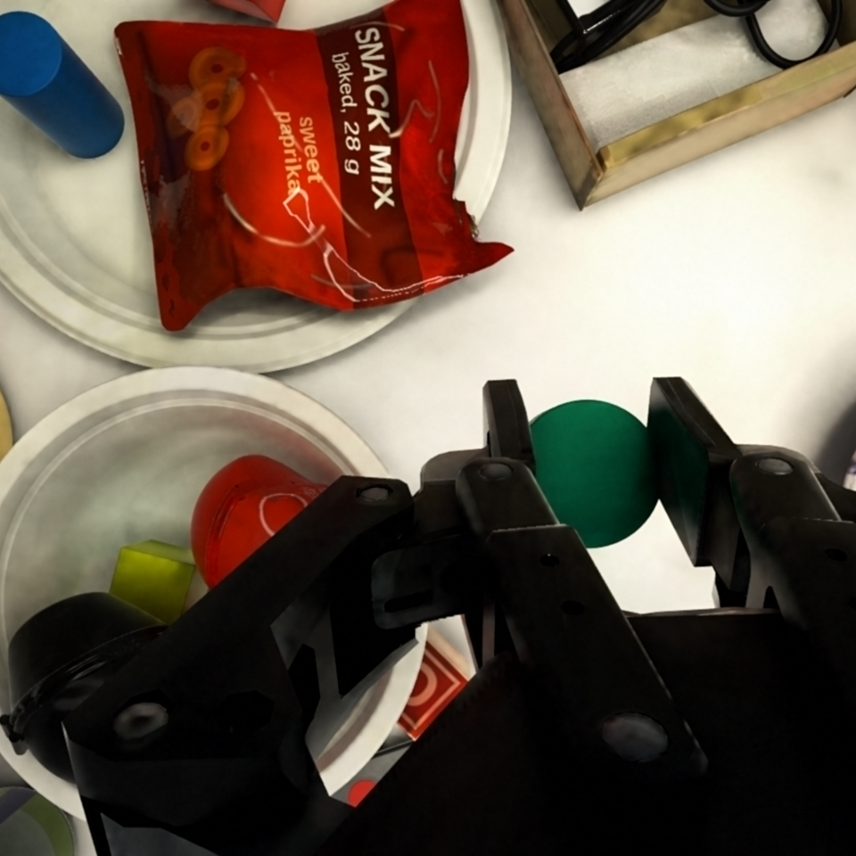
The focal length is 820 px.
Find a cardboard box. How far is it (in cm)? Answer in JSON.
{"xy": [743, 119], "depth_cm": 30.0}
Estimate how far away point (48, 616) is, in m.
0.26
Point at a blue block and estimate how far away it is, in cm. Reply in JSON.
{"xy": [82, 101], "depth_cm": 29.5}
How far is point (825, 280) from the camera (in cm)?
33.2
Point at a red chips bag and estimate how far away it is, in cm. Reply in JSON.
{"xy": [346, 114], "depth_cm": 29.0}
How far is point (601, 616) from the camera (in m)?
0.09
